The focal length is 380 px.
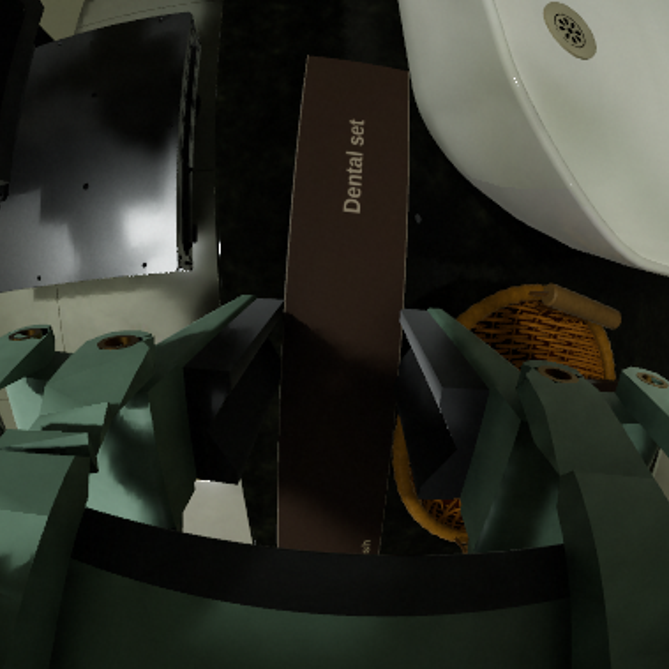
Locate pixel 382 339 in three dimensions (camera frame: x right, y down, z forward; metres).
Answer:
(0.012, 0.001, 0.097)

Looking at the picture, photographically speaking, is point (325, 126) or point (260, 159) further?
point (260, 159)

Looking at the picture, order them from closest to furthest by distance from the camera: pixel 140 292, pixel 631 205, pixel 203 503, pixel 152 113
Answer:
pixel 631 205 < pixel 152 113 < pixel 140 292 < pixel 203 503

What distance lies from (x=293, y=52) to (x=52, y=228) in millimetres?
586

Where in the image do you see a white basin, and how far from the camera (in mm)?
[541,108], 214 mm

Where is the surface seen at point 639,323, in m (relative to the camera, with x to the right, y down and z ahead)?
(0.322, -0.015, 0.306)

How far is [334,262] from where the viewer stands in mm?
94

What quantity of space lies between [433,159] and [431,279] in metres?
0.088

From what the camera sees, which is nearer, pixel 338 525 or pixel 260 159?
pixel 338 525

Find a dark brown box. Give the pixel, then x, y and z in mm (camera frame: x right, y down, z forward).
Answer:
(334,341), at (0, 2, 95)

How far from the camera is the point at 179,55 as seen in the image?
522mm

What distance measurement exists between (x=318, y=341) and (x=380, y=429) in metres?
0.029

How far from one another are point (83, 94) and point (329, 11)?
0.590 meters

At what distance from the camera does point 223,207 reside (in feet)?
0.746

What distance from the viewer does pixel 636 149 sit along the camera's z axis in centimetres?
23.4

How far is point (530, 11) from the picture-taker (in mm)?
204

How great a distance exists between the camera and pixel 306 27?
0.211m

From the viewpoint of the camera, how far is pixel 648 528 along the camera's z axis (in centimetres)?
1.7

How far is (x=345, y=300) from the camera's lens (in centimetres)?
9.5
